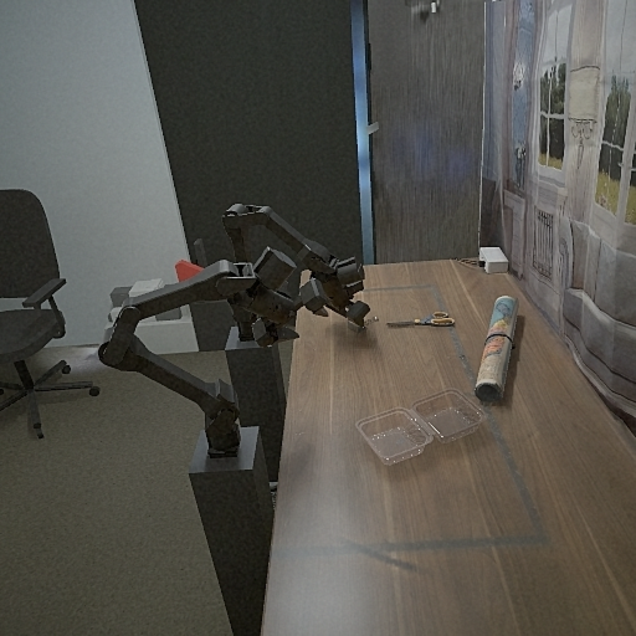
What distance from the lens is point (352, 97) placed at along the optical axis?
2.786 m

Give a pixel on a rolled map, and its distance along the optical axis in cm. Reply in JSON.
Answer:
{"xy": [495, 364], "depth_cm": 130.3}

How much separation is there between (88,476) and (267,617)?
184.4cm

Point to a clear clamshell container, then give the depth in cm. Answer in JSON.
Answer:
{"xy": [452, 414], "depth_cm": 124.2}

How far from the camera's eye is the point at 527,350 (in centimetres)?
144.7

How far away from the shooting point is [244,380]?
165.0 cm

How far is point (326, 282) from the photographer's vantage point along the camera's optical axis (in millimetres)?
1467

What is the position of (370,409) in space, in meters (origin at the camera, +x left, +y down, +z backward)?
(-0.127, 0.220, -1.290)

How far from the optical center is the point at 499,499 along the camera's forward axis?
1019 mm

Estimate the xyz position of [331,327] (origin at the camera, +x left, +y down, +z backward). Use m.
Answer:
(-0.040, 0.029, -1.655)

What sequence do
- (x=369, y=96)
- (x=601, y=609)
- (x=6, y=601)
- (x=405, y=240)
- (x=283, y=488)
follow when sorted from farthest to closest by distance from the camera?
(x=405, y=240) → (x=369, y=96) → (x=6, y=601) → (x=283, y=488) → (x=601, y=609)

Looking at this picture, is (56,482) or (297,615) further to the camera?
(56,482)

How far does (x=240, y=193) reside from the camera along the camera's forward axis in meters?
3.047

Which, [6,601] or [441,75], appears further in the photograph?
[441,75]

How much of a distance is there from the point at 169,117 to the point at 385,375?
214.1 cm

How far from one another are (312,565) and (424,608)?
0.198 metres

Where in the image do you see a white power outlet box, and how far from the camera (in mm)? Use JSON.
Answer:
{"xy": [499, 261], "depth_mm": 1863}

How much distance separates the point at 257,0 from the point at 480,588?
2.655 m

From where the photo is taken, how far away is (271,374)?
1.638m

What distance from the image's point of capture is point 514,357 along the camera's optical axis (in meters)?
1.427

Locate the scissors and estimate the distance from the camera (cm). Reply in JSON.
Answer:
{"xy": [434, 321], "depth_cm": 161.3}
